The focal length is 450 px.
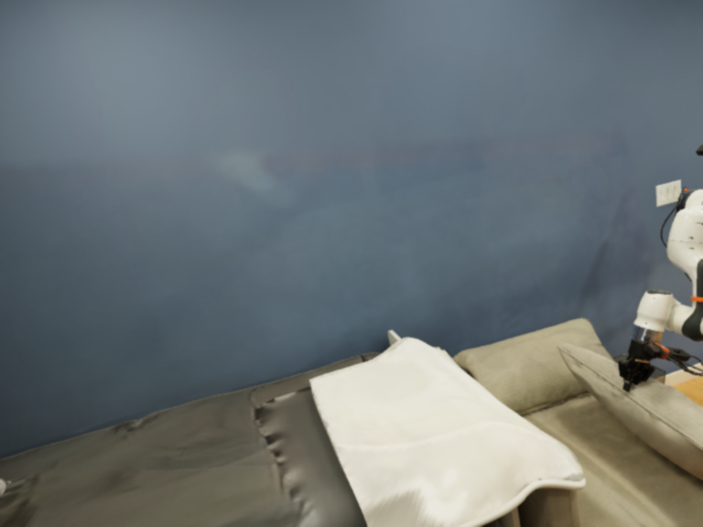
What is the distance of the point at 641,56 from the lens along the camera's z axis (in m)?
2.269

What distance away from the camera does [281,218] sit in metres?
2.002

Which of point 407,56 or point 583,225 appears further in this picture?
point 583,225

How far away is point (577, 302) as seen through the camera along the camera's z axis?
2.452 meters

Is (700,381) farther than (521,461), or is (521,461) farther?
(700,381)

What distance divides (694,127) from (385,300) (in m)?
1.935

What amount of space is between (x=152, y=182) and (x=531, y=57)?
182.3cm

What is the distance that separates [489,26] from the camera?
6.758ft

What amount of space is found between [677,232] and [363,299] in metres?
1.256

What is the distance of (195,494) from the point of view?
137.4 centimetres

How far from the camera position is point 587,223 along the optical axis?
2.375 meters

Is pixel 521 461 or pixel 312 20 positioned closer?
pixel 521 461

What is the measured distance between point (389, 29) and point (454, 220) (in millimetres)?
913

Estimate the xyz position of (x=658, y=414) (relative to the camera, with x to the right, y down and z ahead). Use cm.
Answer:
(96.9, 47.5, 141.3)

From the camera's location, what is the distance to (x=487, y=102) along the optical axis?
6.968 feet

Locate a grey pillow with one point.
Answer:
(677, 425)

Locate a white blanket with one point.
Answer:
(467,475)

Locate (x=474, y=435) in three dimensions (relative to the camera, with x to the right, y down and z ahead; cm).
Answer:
(35.2, 49.3, 128.1)

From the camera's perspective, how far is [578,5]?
214.1 cm
